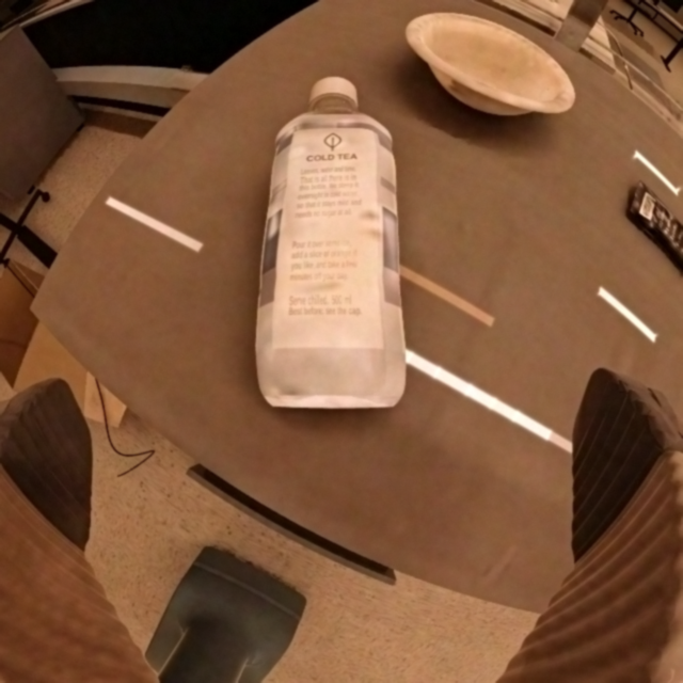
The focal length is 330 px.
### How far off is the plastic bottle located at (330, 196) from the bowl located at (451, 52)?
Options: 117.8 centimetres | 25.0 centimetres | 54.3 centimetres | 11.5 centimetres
25.0 centimetres

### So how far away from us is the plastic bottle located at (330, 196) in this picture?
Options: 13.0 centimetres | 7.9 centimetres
13.0 centimetres

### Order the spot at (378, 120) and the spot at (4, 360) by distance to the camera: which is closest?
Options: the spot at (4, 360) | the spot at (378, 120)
the spot at (378, 120)

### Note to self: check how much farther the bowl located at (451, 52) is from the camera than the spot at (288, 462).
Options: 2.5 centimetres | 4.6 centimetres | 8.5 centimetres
4.6 centimetres

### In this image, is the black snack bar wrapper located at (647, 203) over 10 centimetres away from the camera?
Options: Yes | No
Yes

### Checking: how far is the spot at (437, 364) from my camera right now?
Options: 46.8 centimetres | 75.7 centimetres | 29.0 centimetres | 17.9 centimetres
17.9 centimetres

